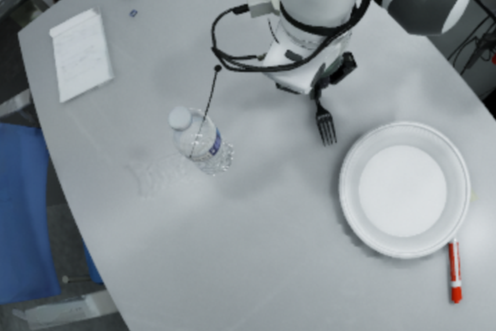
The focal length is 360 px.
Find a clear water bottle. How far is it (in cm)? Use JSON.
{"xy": [201, 135], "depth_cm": 45.0}
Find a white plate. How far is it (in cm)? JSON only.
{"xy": [385, 177], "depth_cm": 57.6}
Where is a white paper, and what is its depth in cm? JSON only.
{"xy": [72, 51], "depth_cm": 70.7}
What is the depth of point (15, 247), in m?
0.697
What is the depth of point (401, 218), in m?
0.553
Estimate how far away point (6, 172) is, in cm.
74.1
